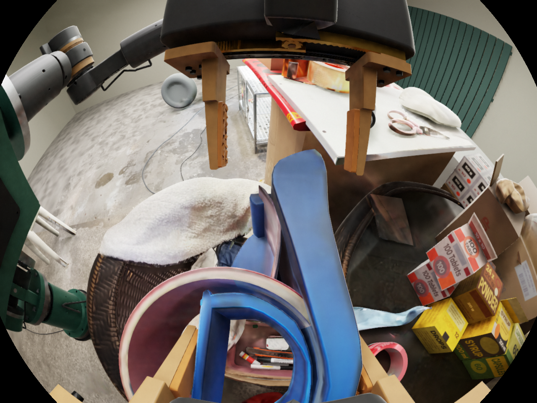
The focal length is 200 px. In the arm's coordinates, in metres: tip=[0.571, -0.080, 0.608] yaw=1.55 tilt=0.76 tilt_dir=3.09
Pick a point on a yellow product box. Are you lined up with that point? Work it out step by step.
Yellow product box: at (434, 333)
Where the gripper would land if lowered straight down: (264, 333)
Error right in the picture ≈ 0.328 m
Error up in the picture ≈ -0.059 m
Picture right, in the arm's axes = (cos(yaw), sin(yaw)) = (cos(1.55), sin(1.55)) = (0.021, 1.000)
Picture up, in the arm's axes = (-sin(yaw), cos(yaw)) = (-1.000, 0.021)
Move = error right × picture right + error up × picture up = 0.328 × (0.021, 1.000) + (-0.059) × (-1.000, 0.021) = (0.066, 0.327) m
New position = tip + move = (0.571, -0.080) + (0.066, 0.327) = (0.637, 0.247) m
Distance to move = √(0.066² + 0.327²) = 0.334 m
Lined up (within 0.02 m)? 0.334 ≥ 0.02, so no
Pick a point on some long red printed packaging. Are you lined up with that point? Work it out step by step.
Long red printed packaging: at (298, 122)
Where the gripper would land if lowered straight down: (264, 333)
Error right in the picture ≈ 0.049 m
Error up in the picture ≈ 0.283 m
Picture right, in the arm's axes = (cos(yaw), sin(yaw)) = (cos(1.55), sin(1.55)) = (0.021, 1.000)
Picture up, in the arm's axes = (-sin(yaw), cos(yaw)) = (-1.000, 0.021)
Move = error right × picture right + error up × picture up = 0.049 × (0.021, 1.000) + 0.283 × (-1.000, 0.021) = (-0.282, 0.055) m
New position = tip + move = (0.571, -0.080) + (-0.282, 0.055) = (0.289, -0.025) m
Distance to move = √((-0.282)² + 0.055²) = 0.287 m
Lined up (within 0.02 m)? 0.287 ≥ 0.02, so no
